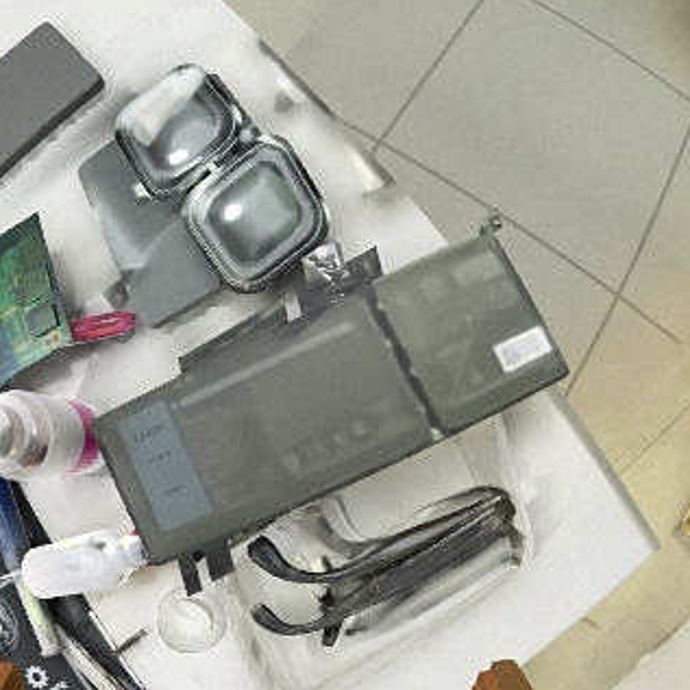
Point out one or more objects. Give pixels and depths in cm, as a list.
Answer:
- circuit board [3, 299]: 29.3 cm
- clear small cup [199, 627]: 29.3 cm
- grey laptop battery [423, 340]: 26.5 cm

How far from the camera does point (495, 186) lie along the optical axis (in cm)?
123.0

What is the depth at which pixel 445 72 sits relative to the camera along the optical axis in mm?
1274

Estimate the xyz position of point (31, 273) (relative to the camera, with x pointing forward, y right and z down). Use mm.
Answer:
(290, -166, -40)

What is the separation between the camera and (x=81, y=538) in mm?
265

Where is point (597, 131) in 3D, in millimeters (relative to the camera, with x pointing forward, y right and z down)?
(1259, 591, -488)

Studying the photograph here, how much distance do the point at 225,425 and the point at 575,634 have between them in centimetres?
113.0

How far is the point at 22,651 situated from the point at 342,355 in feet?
0.85

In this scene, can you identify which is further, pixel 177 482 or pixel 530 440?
pixel 530 440

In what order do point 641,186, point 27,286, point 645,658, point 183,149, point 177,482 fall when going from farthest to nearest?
point 641,186
point 645,658
point 183,149
point 27,286
point 177,482

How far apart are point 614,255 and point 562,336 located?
0.738ft

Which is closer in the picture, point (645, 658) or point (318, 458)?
point (318, 458)

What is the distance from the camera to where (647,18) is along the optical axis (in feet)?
4.34

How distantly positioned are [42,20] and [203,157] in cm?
19.9

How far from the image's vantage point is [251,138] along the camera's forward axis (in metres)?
0.33

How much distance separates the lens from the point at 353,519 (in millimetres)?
306

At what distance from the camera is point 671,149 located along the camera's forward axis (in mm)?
1258

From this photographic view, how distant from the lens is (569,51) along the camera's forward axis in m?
1.29
